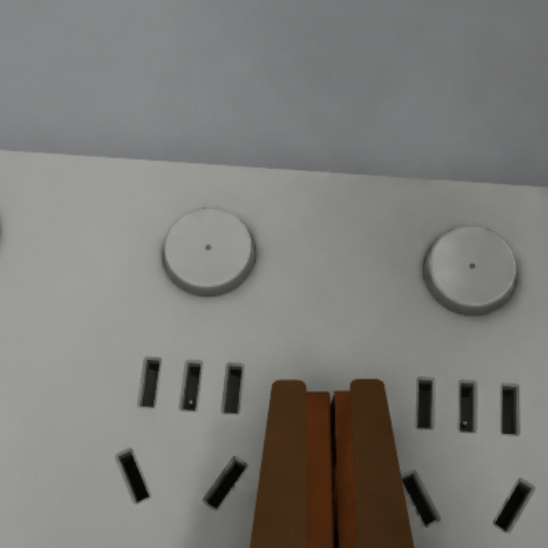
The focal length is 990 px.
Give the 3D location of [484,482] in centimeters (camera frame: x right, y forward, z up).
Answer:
(3.1, 14.4, -3.0)

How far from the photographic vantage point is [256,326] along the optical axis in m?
0.155

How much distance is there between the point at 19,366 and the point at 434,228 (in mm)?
69

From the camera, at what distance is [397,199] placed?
0.163 metres

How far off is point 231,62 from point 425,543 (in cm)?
11.2

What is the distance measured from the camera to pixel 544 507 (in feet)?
0.468

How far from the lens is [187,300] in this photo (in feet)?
0.514

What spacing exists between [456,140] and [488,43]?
0.084ft

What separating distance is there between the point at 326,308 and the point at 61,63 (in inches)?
3.61

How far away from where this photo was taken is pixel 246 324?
0.155 metres

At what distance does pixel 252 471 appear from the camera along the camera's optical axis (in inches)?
5.74

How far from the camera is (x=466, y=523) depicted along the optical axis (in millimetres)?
142

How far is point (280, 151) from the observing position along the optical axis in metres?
0.201

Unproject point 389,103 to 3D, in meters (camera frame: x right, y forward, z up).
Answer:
(0.024, 0.205, 0.036)

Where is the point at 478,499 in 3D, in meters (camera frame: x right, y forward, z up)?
(0.030, 0.143, -0.033)

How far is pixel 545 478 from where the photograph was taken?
14.4 centimetres

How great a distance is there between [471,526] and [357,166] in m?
0.083
